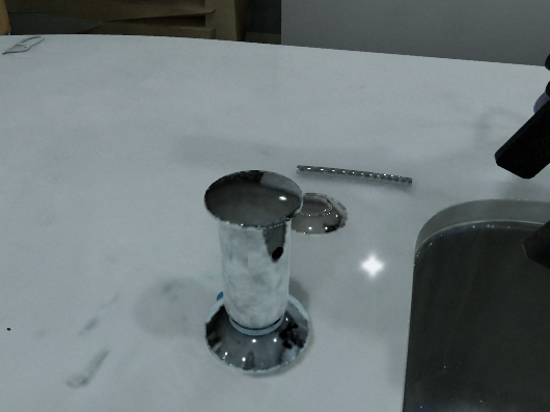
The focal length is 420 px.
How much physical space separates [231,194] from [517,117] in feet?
1.227

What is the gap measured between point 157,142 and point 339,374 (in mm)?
265

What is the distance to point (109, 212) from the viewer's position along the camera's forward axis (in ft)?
0.942

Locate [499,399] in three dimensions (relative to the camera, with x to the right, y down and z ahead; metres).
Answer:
(0.211, 0.181, 0.401)

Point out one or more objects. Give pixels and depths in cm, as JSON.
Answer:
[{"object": "silver flared cylinder", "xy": [248, 207], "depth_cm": 15.2}, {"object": "thin silver rod", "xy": [368, 175], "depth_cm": 31.6}, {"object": "silver domed disc", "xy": [315, 210], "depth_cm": 27.6}]

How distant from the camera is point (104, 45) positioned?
653 millimetres

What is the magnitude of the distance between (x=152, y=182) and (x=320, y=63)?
0.341 metres

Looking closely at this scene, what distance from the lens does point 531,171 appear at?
0.715 ft

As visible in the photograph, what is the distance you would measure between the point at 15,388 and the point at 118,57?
520 millimetres

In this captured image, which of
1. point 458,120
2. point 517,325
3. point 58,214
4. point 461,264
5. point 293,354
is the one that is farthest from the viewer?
point 458,120

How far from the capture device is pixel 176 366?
0.190 m

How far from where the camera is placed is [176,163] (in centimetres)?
34.3

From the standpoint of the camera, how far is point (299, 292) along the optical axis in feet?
0.746

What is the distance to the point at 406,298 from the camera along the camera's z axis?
0.224 meters

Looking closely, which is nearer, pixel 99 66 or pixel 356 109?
pixel 356 109

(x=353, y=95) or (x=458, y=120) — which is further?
(x=353, y=95)

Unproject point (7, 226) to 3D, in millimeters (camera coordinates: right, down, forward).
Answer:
(-176, 14, 273)

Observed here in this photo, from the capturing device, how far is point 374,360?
19.3 centimetres
